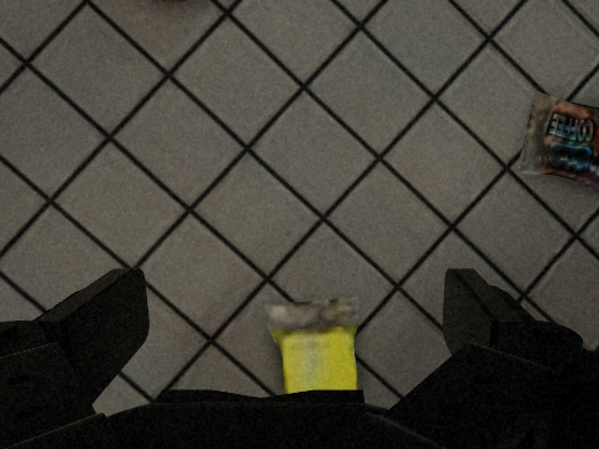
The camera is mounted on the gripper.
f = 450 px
Where along the depth axis is the dark brown wrapped candy @ (589, 154), counting from the camera (mm)? 197 mm
What's the z-distance of the yellow wrapped candy @ (328, 358) from the camera (mm)? 202 mm
I want to know how far the dark brown wrapped candy @ (589, 154) is from the yellow wrapped candy @ (328, 358). Report lengths in mm. 152 mm
The point at (24, 338) or the point at (320, 117): which one is farther away from the camera? The point at (320, 117)
